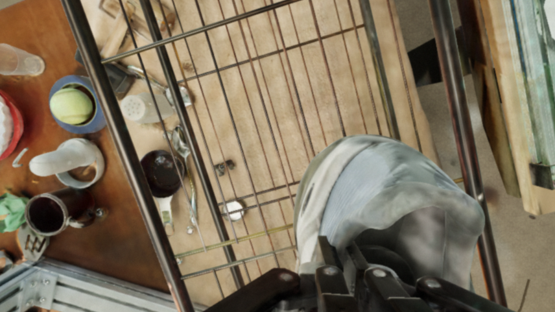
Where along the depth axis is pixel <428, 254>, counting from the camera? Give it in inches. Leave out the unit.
7.0
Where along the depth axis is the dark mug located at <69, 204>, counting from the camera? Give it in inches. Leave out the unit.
20.7
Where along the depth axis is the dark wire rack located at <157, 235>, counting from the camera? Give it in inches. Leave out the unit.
10.4
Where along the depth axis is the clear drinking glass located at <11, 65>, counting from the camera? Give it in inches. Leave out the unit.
20.9
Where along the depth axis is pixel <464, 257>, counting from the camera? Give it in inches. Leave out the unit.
5.5
